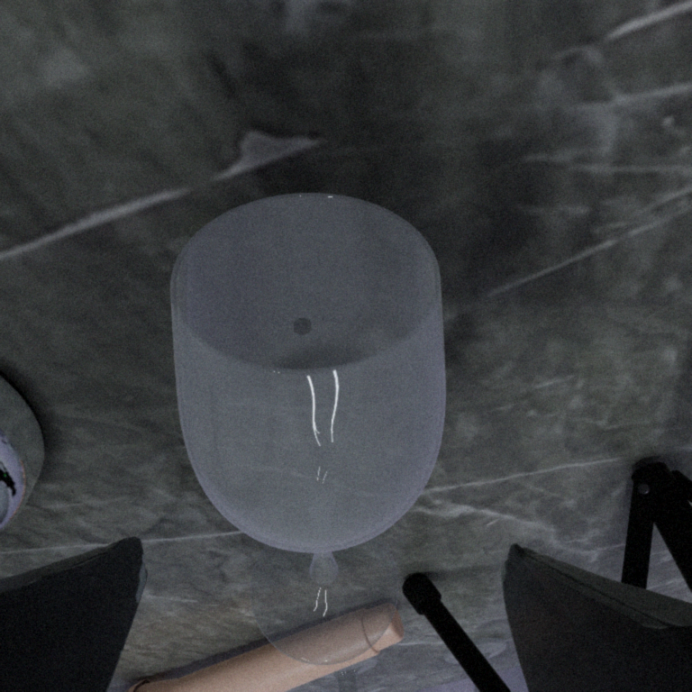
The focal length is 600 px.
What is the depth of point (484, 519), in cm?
34.0
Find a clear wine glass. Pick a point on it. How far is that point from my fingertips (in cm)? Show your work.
Where the fingertips would meet: pixel (321, 529), depth ≈ 13.7 cm
Clear wine glass: pixel (320, 440), depth ≈ 13.0 cm
Ahead = object depth − fingertip depth = 13.0 − 13.7 = -0.7 cm
Right of the fingertips ≈ 0.0 cm
Down from the fingertips ≈ -2.1 cm
Distance = √(ahead² + right² + down²) = √((-0.7)² + 0.0² + (-2.1)²) = 2.2 cm
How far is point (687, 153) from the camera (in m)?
0.178
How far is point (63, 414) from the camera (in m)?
0.223
